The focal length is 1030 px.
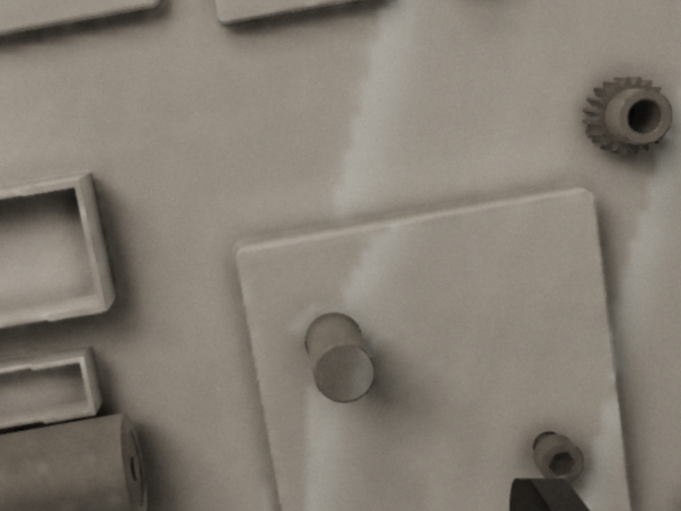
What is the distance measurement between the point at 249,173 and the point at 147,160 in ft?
0.10

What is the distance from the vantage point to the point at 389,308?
0.995 ft

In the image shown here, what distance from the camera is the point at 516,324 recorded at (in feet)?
1.01

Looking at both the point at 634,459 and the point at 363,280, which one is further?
the point at 634,459

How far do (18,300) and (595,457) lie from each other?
18.1 centimetres

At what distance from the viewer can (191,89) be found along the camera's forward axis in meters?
0.30

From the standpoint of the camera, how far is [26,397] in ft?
1.02

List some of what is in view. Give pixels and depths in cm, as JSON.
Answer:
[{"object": "gray peg", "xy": [328, 347], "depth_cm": 26.7}, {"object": "small gray gear", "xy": [656, 121], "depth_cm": 29.7}]

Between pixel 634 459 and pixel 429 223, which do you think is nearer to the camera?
pixel 429 223

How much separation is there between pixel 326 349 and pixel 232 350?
57mm

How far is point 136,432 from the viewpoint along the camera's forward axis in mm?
317

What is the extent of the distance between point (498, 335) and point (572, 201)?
44 millimetres

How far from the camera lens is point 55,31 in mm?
296

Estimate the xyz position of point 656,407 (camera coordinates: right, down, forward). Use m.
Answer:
(0.099, 0.048, 0.330)

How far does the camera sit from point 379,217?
1.024 feet

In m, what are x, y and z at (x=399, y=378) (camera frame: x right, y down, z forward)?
(0.017, 0.037, 0.307)

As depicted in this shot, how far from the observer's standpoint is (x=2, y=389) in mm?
311
